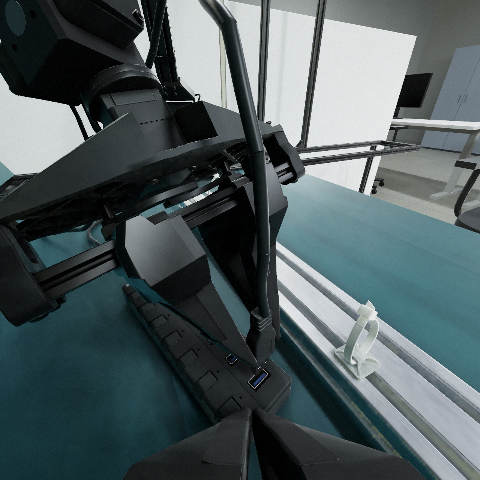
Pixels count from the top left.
* **sideways and up-down end effector shift to the spot at pixel (387, 272):** right: 6 inches, then up: 2 inches
* **sideways and up-down end effector shift to the spot at pixel (289, 377):** right: 1 inch, then up: 0 inches
* **the spot at pixel (387, 272) along-axis offset from the fingertips:** 6 inches
